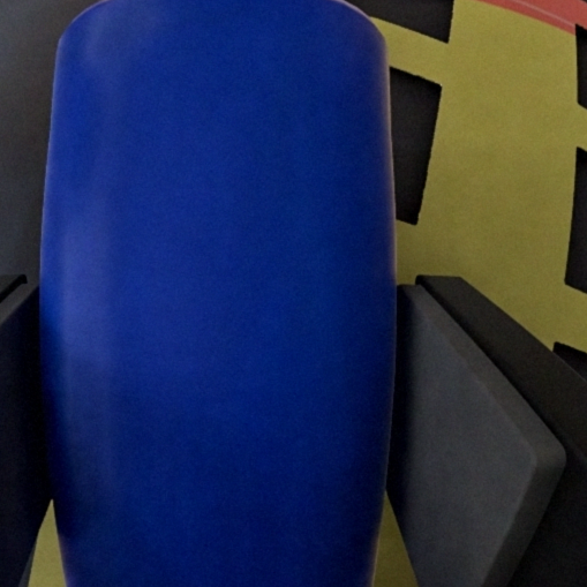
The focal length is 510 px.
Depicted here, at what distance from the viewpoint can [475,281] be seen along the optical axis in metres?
0.110

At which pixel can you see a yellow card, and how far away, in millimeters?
(473, 187), 114 millimeters

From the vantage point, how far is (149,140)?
50mm

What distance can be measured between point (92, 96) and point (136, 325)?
2.7 cm

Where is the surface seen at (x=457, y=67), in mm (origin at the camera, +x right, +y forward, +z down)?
(43, 120, -59)

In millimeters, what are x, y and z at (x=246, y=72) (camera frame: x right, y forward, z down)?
(-5, 51, -24)

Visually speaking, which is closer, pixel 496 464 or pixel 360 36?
pixel 496 464

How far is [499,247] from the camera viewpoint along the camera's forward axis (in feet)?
0.369

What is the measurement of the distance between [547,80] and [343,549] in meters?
0.133

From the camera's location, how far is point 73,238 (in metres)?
0.050

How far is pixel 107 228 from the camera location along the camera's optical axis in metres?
0.049

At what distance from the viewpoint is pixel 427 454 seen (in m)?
0.051

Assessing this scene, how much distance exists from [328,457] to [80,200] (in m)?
0.037

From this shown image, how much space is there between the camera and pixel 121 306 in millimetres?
47

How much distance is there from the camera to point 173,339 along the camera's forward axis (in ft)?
0.154

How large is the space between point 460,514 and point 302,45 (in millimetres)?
52
